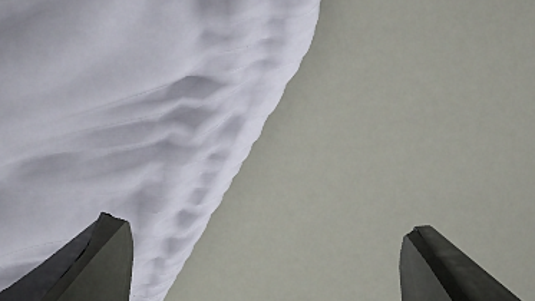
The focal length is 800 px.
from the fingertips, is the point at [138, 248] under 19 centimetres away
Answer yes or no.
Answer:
Yes
